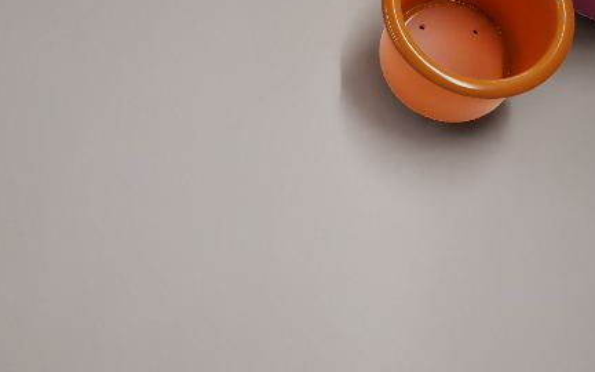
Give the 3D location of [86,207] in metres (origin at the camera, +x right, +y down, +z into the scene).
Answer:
(-0.057, 0.006, 0.198)

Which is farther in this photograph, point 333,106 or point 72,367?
point 333,106

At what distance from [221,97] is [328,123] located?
32 millimetres

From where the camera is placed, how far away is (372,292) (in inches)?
7.78

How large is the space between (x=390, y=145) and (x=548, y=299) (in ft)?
0.200

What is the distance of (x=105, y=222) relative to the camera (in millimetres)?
197

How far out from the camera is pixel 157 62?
0.692 ft

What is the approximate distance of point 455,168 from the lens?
20.9 cm

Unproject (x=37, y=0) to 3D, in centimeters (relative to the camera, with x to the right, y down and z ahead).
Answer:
(-7.7, -5.5, 21.3)

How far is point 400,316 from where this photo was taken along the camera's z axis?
0.645ft

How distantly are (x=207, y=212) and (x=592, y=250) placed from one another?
10.9 centimetres

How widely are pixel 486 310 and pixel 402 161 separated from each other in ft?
0.154

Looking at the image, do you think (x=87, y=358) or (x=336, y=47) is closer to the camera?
(x=87, y=358)

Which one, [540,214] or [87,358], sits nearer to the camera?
[87,358]

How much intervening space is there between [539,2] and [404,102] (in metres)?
0.046

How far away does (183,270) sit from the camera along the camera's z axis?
0.195 m

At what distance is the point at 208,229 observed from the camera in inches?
7.83

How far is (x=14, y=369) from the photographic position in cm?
18.5

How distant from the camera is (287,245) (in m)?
0.199

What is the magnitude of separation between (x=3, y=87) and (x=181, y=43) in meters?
0.052

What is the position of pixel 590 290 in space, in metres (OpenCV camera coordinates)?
(0.081, 0.029, 0.203)
